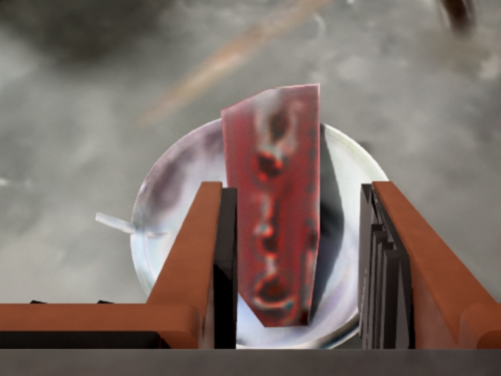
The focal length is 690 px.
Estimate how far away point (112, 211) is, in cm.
26.8
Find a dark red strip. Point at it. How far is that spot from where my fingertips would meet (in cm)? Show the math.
Where the fingertips would meet: at (296, 243), depth ≈ 14.3 cm
Dark red strip: at (265, 161), depth ≈ 23.5 cm
Forward = object depth - fingertip depth = 23.5 - 14.3 = 9.2 cm
Right of the fingertips ≈ -0.4 cm
Down from the fingertips ≈ -1.4 cm
Total distance = sqrt(forward^2 + right^2 + down^2) = sqrt(9.2^2 + (-0.4)^2 + (-1.4)^2) = 9.3 cm
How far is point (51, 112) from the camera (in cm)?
29.4
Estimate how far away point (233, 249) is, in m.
0.110
